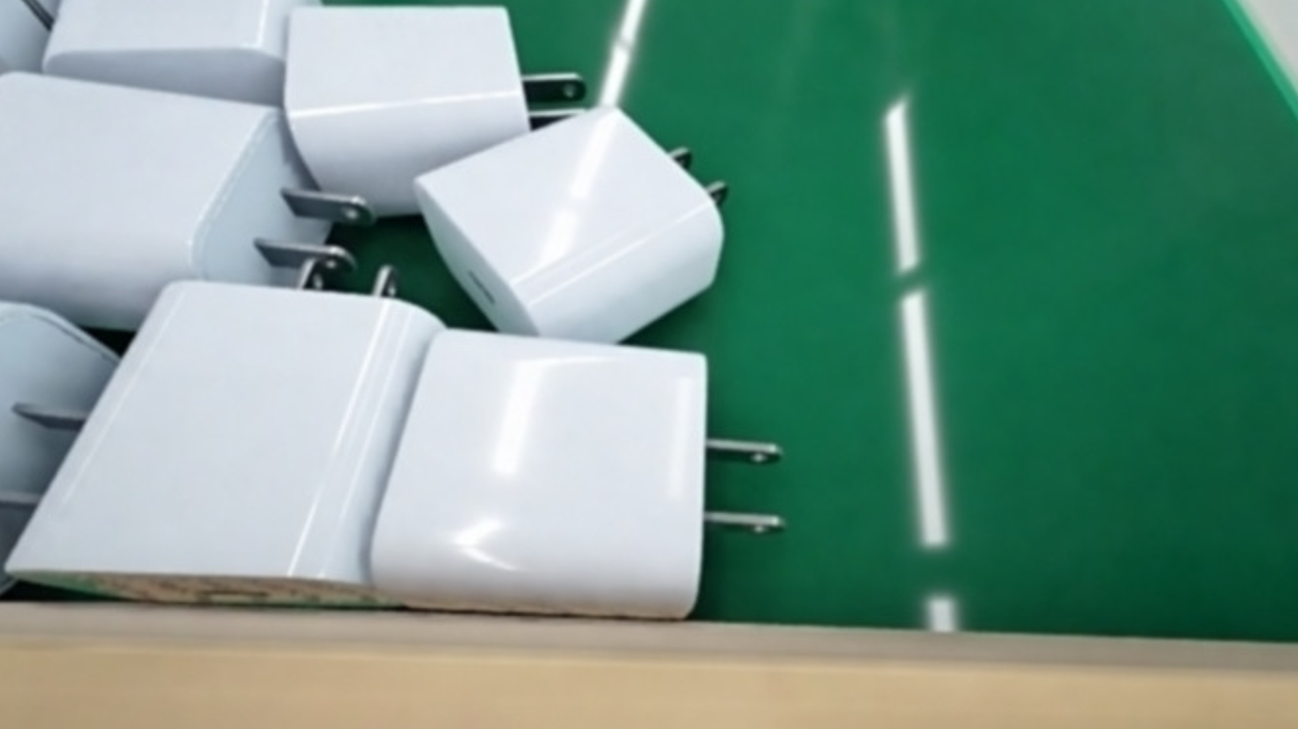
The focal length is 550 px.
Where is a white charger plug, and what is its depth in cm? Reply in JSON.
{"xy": [577, 527], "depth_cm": 7.4}
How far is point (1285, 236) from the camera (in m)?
0.17
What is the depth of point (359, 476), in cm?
7.4
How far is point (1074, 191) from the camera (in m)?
0.17
